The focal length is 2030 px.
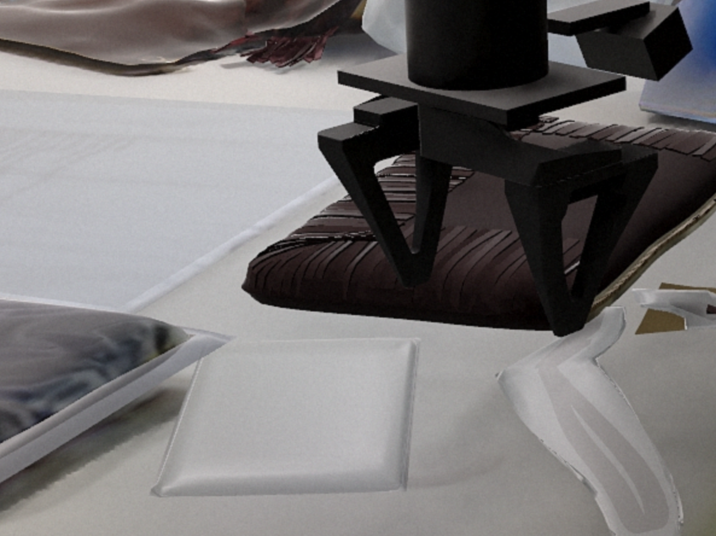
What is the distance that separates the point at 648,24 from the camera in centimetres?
85.5

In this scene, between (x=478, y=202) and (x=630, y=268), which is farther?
(x=478, y=202)

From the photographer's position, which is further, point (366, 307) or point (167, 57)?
point (167, 57)

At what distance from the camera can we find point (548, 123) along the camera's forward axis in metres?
1.14

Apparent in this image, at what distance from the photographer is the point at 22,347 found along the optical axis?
2.841 feet

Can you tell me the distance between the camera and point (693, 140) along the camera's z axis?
3.639 ft

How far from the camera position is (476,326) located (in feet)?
3.02

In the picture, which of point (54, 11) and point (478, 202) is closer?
point (478, 202)

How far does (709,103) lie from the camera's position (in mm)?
1242

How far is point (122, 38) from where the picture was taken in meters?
1.55

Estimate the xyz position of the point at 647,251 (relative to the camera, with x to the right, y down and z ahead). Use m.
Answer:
(0.139, -0.008, 0.972)

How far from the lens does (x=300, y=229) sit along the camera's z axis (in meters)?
0.99

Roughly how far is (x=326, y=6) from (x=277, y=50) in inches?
2.08

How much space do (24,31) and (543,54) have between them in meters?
0.87

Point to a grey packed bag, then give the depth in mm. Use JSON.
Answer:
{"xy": [45, 403], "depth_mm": 830}

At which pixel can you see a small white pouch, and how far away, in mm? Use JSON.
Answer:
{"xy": [326, 443], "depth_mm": 811}

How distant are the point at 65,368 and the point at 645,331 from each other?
26.0 cm

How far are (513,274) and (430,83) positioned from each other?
0.14 metres

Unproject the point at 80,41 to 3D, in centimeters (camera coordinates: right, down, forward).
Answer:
(-21.2, -17.3, 155.0)
